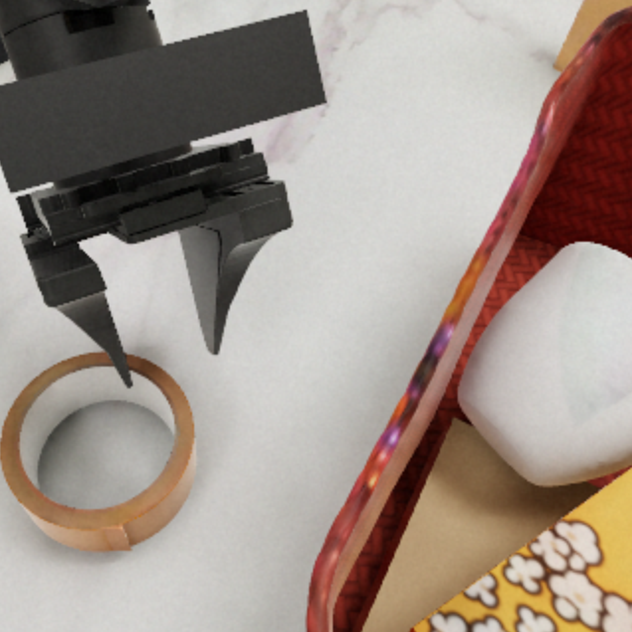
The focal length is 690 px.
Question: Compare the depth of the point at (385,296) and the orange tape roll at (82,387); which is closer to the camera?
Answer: orange tape roll at (82,387)

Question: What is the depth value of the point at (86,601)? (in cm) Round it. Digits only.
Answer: 32

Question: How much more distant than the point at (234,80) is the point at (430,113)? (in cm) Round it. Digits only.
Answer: 36

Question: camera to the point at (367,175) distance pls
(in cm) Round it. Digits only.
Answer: 50

